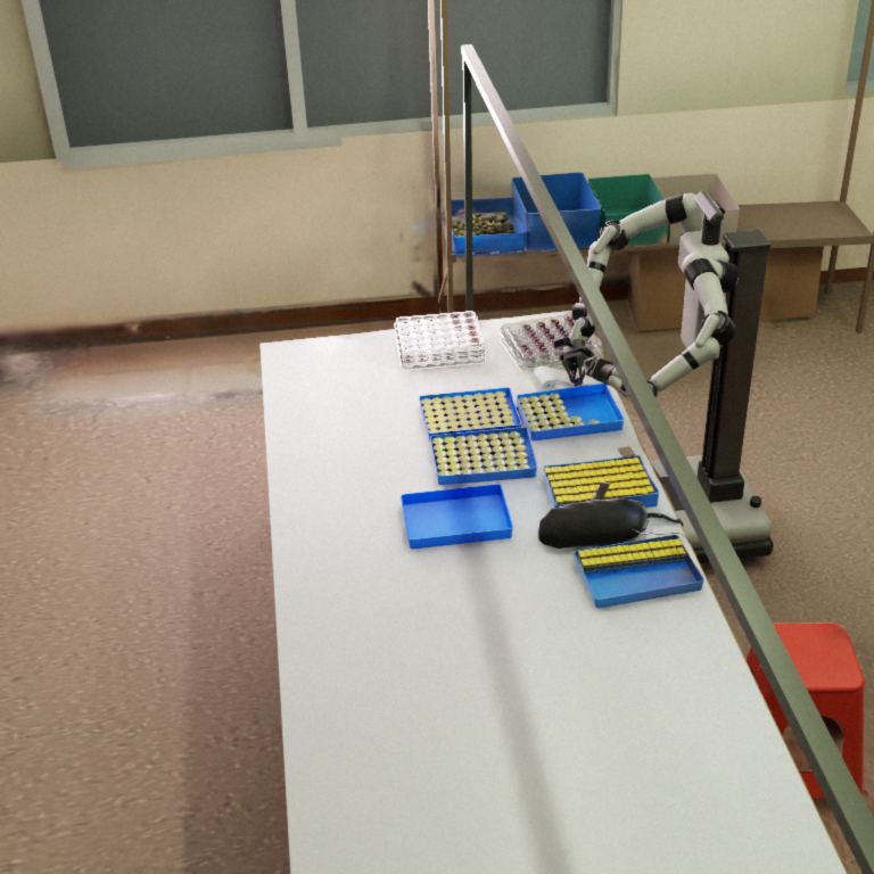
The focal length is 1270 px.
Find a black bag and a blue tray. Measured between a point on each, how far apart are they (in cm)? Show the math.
Black bag: at (583, 520), depth ≈ 363.9 cm
Blue tray: at (682, 579), depth ≈ 354.2 cm
Gap in the image plane ≈ 30.9 cm
Depth gap = 363.9 − 354.2 = 9.7 cm
Distance = √(gap in the image plane² + depth gap²) = √(30.9² + 9.7²) = 32.4 cm
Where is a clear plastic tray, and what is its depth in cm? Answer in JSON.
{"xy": [520, 334], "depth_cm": 457.6}
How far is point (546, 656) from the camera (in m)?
3.32
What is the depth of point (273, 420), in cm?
426.0
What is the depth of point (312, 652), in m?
3.36
